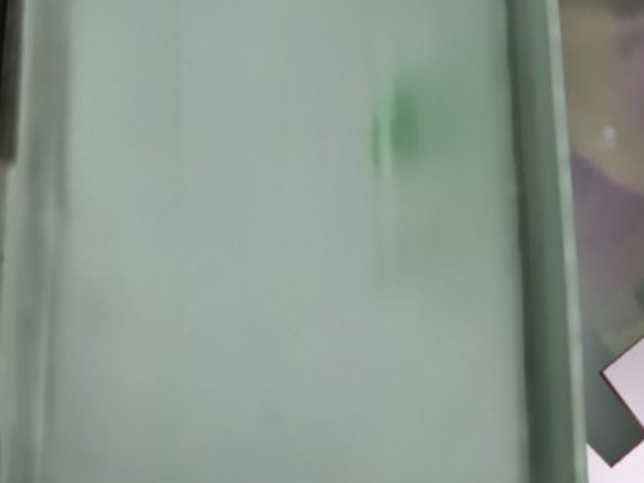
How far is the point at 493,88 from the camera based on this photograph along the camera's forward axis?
12.7cm

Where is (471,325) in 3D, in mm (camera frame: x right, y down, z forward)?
(21, 12, 120)

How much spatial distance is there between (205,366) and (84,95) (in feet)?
0.146

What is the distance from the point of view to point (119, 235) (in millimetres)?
115

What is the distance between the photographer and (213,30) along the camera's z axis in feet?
0.404

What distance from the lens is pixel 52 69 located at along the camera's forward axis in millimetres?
118

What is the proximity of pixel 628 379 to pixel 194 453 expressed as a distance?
65mm

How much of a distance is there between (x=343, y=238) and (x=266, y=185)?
0.014 meters

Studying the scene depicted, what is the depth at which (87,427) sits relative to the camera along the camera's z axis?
11.1cm

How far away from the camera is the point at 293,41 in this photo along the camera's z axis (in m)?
0.124

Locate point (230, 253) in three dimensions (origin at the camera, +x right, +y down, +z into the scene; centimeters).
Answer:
(-1.3, 0.2, 11.7)

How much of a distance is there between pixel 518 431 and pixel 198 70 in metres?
0.070

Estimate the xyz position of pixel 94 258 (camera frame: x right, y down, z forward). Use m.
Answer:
(-0.033, 0.002, 0.114)

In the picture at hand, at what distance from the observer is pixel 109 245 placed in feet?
0.375

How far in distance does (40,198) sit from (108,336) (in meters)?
0.022

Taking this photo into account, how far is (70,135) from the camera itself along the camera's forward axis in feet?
0.384

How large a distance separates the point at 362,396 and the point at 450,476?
16 millimetres

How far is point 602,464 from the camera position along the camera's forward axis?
12.3 centimetres
